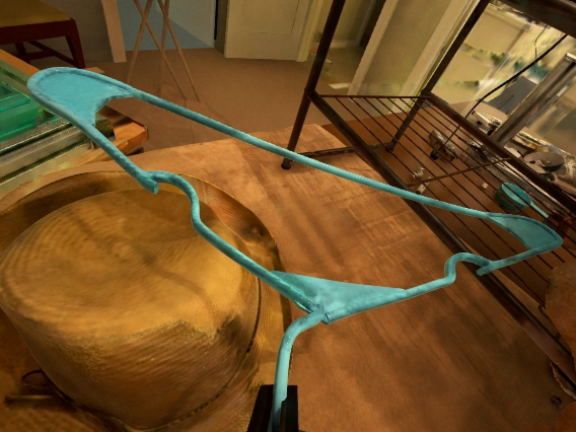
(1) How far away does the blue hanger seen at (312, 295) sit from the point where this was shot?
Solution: about 153 mm
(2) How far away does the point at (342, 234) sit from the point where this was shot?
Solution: about 429 mm
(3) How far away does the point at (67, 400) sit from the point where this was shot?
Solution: about 201 mm
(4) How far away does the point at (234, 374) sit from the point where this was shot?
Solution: about 221 mm
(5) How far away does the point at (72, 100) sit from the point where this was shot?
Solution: about 182 mm
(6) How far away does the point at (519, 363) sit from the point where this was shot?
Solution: about 359 mm
